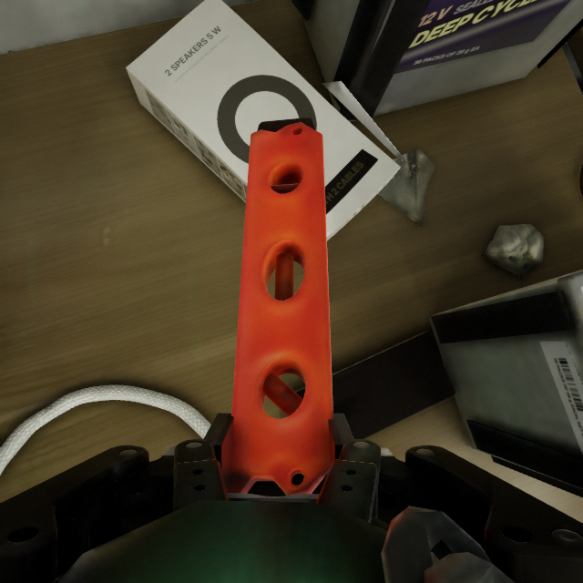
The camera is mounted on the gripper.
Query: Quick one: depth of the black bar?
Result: about 16.9 in
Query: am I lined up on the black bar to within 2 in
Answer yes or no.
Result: no
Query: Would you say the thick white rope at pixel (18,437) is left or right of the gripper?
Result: left
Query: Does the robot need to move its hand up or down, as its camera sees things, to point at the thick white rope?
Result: down
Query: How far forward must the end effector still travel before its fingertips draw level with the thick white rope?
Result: about 7.9 in
